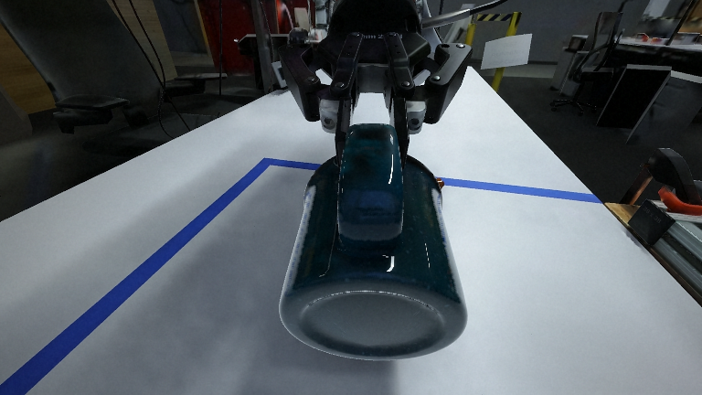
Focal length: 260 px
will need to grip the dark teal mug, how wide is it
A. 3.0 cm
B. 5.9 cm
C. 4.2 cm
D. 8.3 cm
D
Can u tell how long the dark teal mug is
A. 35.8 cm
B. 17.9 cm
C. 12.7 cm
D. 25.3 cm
C
